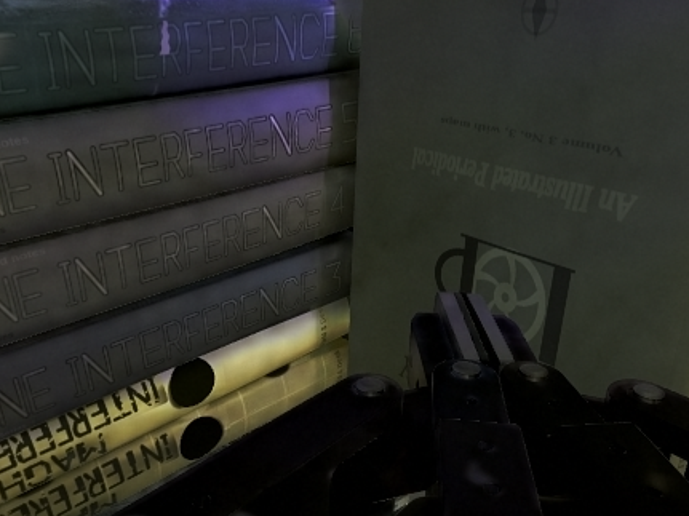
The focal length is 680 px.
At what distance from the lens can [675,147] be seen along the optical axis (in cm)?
19.6

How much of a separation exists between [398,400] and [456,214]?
16.0 cm

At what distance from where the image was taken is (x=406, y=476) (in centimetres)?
11.8

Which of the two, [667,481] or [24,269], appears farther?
[24,269]

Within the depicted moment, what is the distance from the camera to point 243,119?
28.6 cm

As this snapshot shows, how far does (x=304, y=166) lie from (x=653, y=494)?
25.0 centimetres

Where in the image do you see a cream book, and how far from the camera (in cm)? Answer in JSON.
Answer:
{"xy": [211, 428], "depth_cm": 33.1}

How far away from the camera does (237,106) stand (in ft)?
0.93

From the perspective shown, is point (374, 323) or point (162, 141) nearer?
point (162, 141)

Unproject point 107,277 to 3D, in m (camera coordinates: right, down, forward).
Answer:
(-0.095, 0.008, 0.272)

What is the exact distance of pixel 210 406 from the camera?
33.0 cm

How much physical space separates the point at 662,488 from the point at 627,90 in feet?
0.49

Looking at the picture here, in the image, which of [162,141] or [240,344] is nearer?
[162,141]

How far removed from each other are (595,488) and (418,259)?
0.20 meters

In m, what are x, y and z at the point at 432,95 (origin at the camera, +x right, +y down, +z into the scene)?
(0.034, -0.062, 0.264)

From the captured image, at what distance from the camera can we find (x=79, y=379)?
0.910ft

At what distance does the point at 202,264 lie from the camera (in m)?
0.30

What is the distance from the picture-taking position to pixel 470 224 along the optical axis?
25.9 cm
